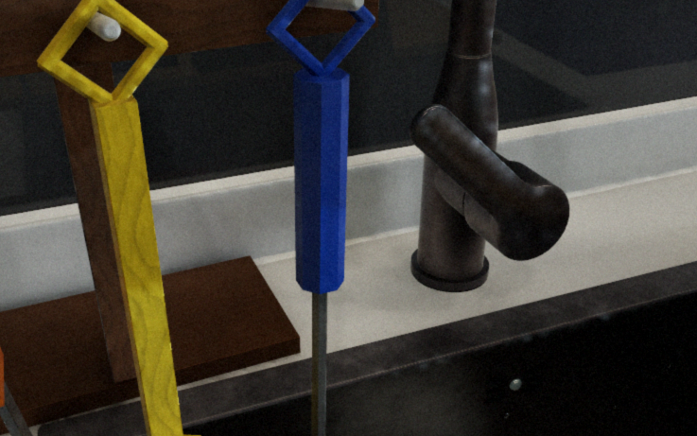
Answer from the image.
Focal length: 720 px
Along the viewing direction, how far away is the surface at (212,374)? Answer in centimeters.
The z-distance from the camera to the surface at (212,374) is 36.7 centimeters.
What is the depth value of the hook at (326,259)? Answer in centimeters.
The hook at (326,259) lies at roughly 23.1 centimeters from the camera.
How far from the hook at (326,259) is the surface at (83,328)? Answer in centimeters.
In the real scene, the surface at (83,328) and the hook at (326,259) are separated by 20.8 centimeters, point to point.
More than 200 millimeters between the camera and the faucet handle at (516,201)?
yes
